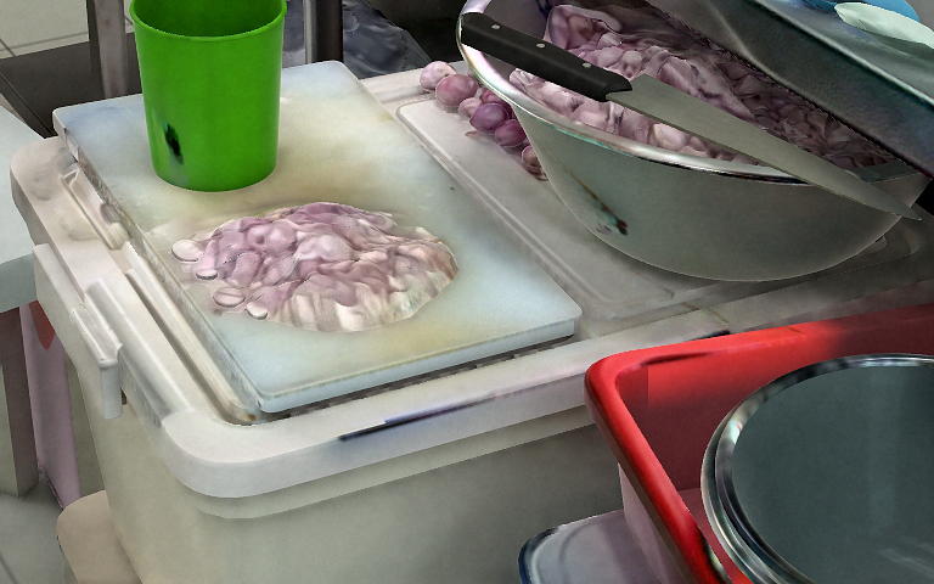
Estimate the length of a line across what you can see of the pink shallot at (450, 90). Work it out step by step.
True size ≈ 3.0 cm
Opposite edges: (435, 90), (476, 90)
Size in pixels = 476 - 435 = 41 px
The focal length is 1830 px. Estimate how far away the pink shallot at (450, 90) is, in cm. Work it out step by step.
Distance from the camera = focal length × true size / size in pixels = 1830 × 3.0 / 41 = 133.9 cm
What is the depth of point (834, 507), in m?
0.98
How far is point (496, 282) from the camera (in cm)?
110.6
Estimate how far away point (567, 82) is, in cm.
107.4
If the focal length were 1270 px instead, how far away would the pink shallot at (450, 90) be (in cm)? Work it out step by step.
Distance from the camera = focal length × true size / size in pixels = 1270 × 3.0 / 41 = 92.9 cm
